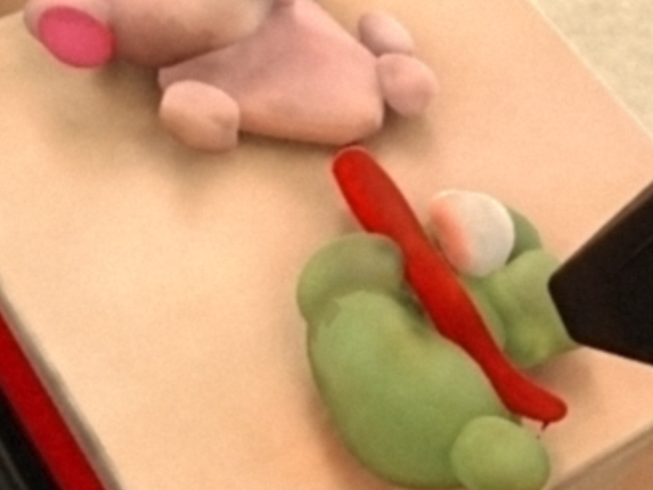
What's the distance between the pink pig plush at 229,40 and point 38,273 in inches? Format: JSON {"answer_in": 2.4}
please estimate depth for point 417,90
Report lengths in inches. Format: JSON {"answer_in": 13.2}
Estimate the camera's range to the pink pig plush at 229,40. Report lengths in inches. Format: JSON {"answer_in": 12.8}
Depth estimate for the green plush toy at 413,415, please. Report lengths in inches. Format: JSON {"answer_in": 11.1}
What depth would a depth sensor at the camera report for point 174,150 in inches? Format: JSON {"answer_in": 13.1}
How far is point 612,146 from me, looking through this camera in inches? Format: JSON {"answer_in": 13.9}
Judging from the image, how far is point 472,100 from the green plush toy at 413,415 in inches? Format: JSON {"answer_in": 3.8}
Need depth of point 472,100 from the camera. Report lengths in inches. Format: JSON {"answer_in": 13.9}
